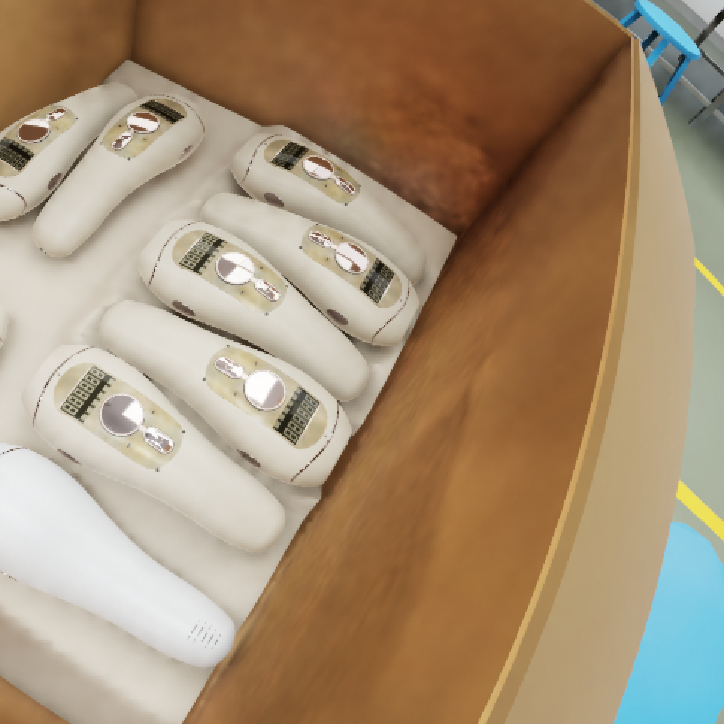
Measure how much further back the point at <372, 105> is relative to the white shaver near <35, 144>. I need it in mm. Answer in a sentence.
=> Relative to the camera, the point at <372, 105> is deeper than the white shaver near <35, 144> by 97 mm.
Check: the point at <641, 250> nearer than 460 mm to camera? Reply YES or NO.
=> YES
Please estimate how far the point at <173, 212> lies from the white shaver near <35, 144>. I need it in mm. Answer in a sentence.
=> The distance from the point at <173, 212> to the white shaver near <35, 144> is 130 mm.
